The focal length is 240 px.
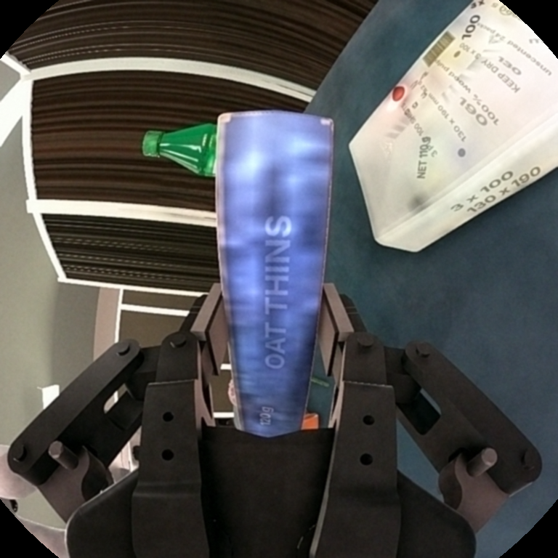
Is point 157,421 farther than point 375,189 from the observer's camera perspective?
No

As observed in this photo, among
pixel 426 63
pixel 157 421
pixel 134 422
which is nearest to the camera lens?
pixel 157 421

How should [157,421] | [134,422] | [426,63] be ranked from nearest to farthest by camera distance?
[157,421], [134,422], [426,63]

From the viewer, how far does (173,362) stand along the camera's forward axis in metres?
0.06

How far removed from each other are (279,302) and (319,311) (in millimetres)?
17

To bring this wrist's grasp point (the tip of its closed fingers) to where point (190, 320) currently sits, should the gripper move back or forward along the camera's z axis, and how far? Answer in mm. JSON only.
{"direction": "back", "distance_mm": 22}

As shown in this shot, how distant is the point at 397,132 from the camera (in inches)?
4.31

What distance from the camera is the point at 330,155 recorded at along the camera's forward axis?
7.5 centimetres

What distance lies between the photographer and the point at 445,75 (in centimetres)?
7.1

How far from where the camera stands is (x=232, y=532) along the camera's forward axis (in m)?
0.03

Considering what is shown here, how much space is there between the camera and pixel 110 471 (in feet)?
0.70

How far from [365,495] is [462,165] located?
0.380 feet

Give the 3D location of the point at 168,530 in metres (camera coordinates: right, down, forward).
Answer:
(-0.016, 0.037, 0.019)

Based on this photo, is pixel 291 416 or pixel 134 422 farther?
pixel 291 416

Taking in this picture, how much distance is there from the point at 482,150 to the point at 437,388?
0.09m

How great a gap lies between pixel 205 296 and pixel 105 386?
6.0 cm

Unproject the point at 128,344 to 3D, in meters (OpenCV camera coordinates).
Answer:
(-0.047, 0.020, 0.064)

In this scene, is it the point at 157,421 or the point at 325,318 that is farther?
the point at 325,318

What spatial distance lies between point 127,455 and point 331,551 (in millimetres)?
365

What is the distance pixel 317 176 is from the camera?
0.255ft

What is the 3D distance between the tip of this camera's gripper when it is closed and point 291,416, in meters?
0.07

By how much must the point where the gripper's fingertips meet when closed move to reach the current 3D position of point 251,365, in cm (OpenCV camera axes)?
(-1.1, 2.9, 0.2)

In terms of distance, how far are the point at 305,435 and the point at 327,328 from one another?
47 mm

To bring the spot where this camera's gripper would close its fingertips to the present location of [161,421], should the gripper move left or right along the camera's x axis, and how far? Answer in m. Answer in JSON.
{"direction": "left", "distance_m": 0.022}

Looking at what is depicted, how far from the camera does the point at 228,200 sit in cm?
7.9

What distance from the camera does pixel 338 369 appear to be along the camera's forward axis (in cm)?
7.5

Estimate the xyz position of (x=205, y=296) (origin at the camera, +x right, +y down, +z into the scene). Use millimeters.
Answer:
(-32, 7, 104)
